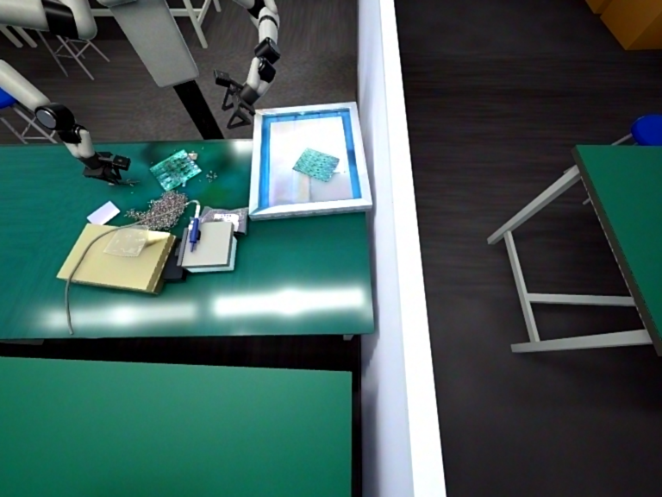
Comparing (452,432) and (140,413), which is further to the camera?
(452,432)

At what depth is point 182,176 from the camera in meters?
1.009

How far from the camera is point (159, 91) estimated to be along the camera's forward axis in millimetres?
2350

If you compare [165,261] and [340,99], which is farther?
[340,99]

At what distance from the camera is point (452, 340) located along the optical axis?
4.805ft

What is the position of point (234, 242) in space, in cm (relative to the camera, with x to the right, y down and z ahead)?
(-32.2, -2.1, 87.3)

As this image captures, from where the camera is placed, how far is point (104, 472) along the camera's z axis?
2.135 ft

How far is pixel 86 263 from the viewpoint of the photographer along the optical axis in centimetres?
81.0

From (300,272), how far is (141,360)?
48.92 inches

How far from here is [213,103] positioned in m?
2.274

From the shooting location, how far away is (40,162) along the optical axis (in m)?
1.057

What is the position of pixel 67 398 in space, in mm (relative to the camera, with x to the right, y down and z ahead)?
(-718, 408, 718)

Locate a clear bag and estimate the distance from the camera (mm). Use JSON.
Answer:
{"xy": [127, 239], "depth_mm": 833}

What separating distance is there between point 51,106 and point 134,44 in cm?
37.4

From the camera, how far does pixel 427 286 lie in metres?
1.589

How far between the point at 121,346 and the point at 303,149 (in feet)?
4.913

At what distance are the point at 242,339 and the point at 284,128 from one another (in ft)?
3.691

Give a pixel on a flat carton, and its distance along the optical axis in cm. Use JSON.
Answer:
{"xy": [91, 273], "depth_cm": 79.7}

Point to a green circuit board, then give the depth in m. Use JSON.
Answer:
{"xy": [167, 167], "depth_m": 1.027}

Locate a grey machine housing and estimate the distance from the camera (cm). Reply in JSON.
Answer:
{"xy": [213, 242], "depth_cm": 83.0}

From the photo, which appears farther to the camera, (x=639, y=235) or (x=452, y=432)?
(x=452, y=432)
